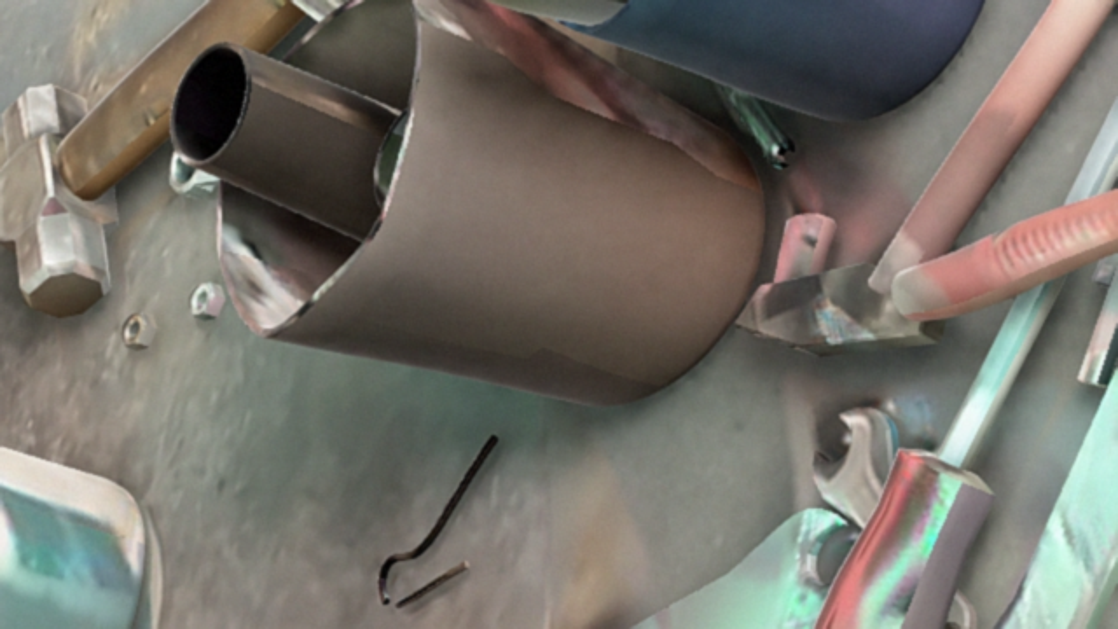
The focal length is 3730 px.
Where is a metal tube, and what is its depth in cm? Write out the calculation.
Location: (275, 126)
Endpoints: (259, 195), (312, 75)
Span in the image = √((312 - 259)² + (195 - 75)²) = 131 px
Real span ≈ 3.9 cm
Depth = focal length × real span / span in the image = 3730 × 3.9 / 131 = 111.0 cm
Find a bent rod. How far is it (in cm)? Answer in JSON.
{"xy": [386, 598], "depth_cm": 121.2}
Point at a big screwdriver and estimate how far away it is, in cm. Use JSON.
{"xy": [876, 575], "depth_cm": 101.2}
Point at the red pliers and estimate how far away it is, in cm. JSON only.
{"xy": [1015, 252], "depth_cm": 100.0}
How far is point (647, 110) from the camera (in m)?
1.11
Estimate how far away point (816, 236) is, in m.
1.10
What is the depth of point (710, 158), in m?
1.12
